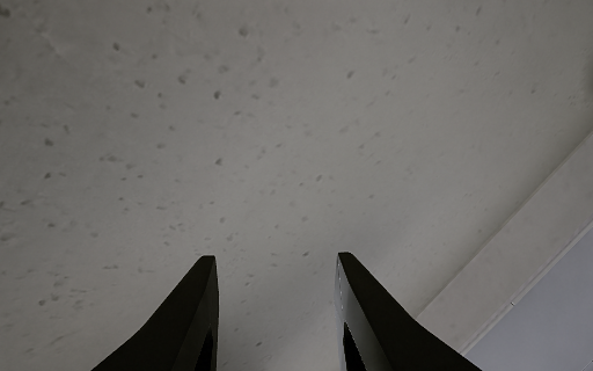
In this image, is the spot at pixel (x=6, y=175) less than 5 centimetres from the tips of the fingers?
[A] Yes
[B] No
B
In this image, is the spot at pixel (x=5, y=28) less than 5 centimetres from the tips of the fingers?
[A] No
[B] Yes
A
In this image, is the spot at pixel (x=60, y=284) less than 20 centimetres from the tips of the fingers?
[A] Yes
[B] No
A
